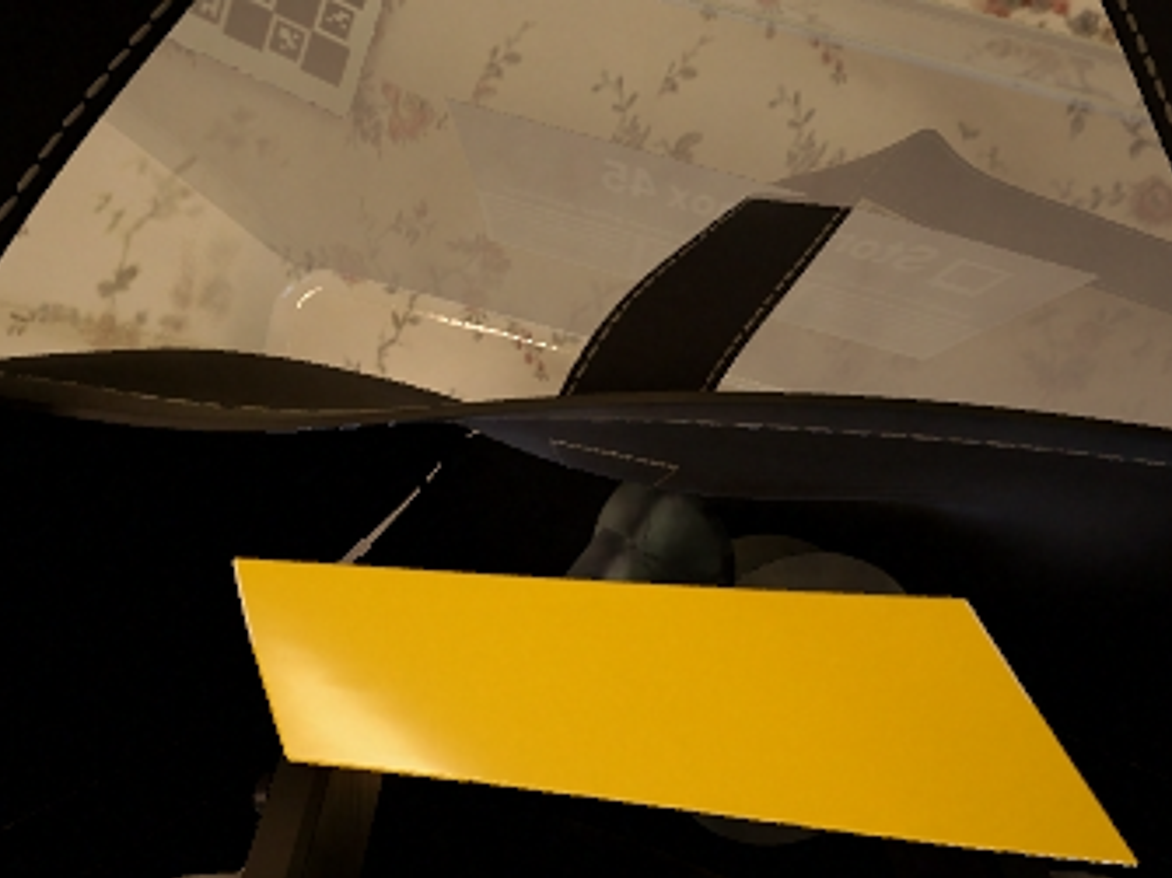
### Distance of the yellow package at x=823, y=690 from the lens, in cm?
7.3 cm

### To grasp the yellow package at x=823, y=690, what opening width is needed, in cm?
2.2 cm

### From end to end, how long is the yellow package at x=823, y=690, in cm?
8.4 cm

